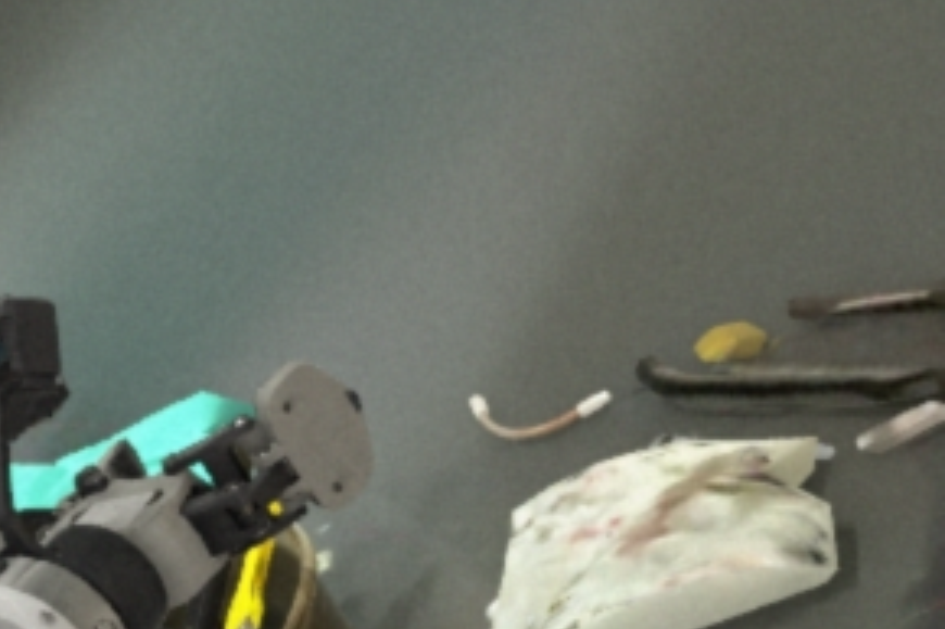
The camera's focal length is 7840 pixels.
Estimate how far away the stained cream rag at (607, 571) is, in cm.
349.2
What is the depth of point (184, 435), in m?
3.828
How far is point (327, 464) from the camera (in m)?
3.157
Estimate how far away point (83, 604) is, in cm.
309.6
